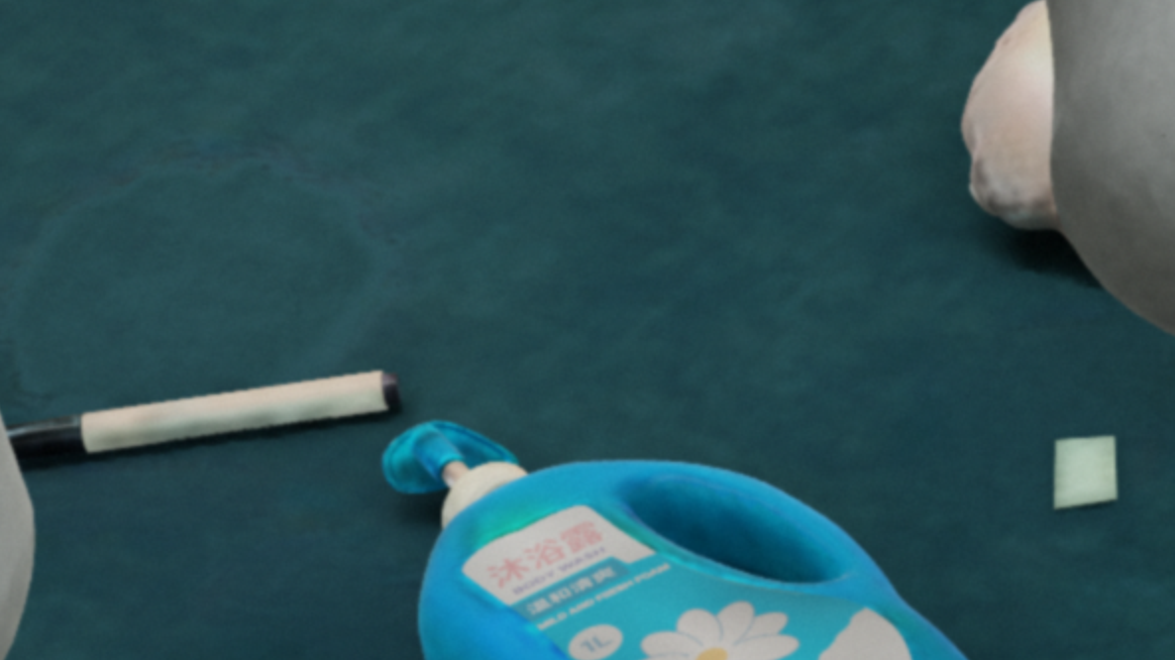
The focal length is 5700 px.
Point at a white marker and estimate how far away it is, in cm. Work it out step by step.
Pixel: (240, 403)
Opposite edges: (81, 433), (399, 388)
Size in pixels = √((399 - 81)² + (433 - 388)²) = 321 px
True size ≈ 11.5 cm
Distance from the camera = focal length · true size / size in pixels = 5700 · 11.5 / 321 = 204.2 cm
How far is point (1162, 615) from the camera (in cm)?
183.1
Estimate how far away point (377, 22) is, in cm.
222.9
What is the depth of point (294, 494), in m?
1.985
